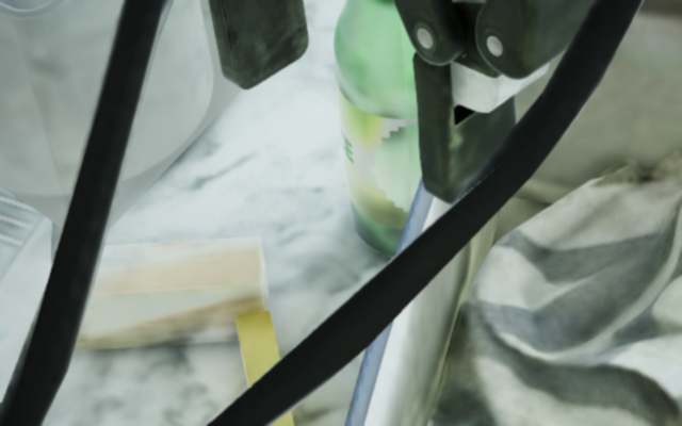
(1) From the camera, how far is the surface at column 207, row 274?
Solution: 677 mm
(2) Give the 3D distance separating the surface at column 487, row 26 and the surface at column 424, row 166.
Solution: 50 mm
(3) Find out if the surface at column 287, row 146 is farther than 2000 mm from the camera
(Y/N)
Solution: N
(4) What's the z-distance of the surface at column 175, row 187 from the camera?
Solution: 749 mm
